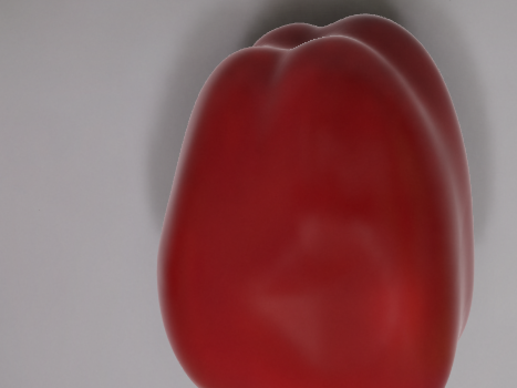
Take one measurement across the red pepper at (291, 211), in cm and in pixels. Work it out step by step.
Physical span: about 7.3 cm
Edges: (172, 183), (474, 256)
Span in pixels = sqrt((474 - 172)^2 + (256 - 183)^2) = 311 px
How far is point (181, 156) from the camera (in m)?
0.184
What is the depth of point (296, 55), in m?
0.171
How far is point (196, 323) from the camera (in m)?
0.179
